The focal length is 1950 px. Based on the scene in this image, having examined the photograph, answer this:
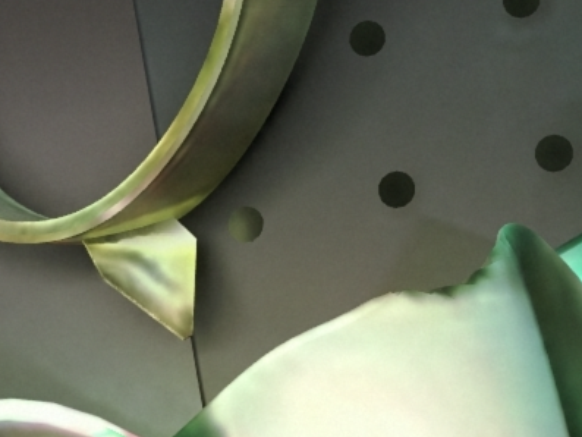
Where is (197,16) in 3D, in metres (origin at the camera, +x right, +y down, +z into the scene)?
(-0.016, -0.033, 0.324)

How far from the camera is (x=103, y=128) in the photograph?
338 millimetres

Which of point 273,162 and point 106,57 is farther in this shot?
point 106,57

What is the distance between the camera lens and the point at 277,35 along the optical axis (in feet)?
0.990

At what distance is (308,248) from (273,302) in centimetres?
1.0

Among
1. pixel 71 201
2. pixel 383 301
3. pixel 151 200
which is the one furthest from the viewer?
pixel 71 201

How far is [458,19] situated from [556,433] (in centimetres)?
13.6

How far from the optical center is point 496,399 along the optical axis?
0.184m

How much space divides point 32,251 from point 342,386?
16.3 cm

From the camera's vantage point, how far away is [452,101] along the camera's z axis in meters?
0.311

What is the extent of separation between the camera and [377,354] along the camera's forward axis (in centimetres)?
18.1

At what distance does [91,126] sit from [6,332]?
39mm

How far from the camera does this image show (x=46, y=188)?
1.112 ft

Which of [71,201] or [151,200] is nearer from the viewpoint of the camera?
[151,200]

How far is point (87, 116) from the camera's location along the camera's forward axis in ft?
1.113

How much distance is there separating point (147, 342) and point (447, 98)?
0.217ft

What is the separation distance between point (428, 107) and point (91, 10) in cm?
6.7

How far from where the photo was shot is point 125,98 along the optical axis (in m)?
0.338

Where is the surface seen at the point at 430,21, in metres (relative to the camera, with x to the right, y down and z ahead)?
(0.022, -0.031, 0.314)

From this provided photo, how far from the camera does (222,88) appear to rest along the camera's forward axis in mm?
292

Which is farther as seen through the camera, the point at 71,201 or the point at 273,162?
the point at 71,201

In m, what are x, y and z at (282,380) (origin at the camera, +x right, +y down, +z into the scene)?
(-0.001, 0.015, 0.184)

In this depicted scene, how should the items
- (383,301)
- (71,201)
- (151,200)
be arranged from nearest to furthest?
(383,301)
(151,200)
(71,201)
